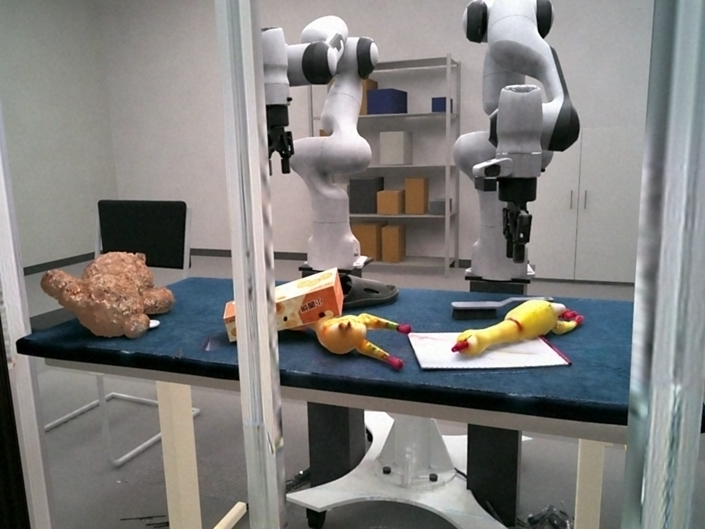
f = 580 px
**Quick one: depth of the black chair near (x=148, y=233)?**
approximately 7.8 ft

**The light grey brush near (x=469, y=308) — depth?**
approximately 3.9 ft

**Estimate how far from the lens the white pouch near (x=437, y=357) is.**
approximately 3.2 ft

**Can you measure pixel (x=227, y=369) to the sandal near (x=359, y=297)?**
approximately 1.3 ft

